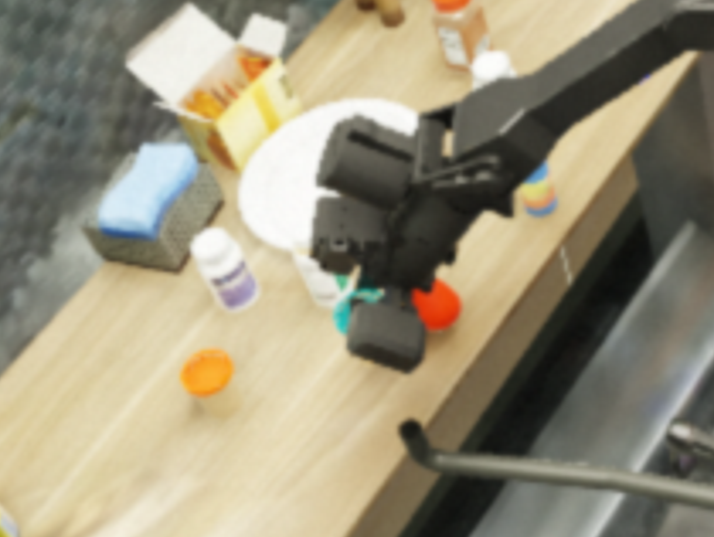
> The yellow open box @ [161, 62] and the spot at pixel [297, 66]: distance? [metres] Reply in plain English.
approx 0.18 m
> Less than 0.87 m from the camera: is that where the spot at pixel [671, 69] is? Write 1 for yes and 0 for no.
0
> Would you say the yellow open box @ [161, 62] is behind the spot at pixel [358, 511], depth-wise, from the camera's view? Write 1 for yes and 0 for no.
1
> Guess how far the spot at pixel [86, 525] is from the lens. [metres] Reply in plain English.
Looks like 1.30 m.
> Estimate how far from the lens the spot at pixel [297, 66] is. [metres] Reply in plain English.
Around 1.65 m.
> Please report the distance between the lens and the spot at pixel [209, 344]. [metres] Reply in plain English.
Its depth is about 1.40 m.
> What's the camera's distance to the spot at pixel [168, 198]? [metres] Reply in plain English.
Depth: 1.45 m.
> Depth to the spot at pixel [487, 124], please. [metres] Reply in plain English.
Roughly 1.01 m from the viewpoint.
